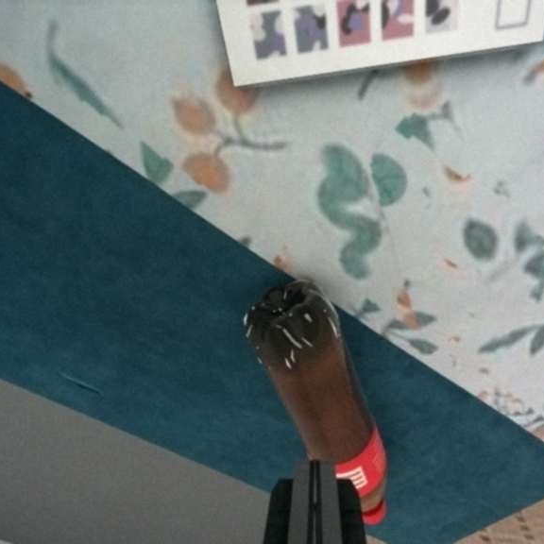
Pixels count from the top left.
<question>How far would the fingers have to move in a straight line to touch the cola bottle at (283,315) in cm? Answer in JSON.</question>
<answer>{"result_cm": 9}</answer>
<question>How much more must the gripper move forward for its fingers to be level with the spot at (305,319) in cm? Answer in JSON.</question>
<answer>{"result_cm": 8}</answer>
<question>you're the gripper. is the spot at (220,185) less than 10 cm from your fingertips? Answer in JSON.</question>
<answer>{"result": false}</answer>
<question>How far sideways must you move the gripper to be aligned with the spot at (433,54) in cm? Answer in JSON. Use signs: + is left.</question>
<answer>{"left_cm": -5}</answer>
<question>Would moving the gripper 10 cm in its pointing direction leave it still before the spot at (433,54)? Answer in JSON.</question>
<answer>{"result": false}</answer>
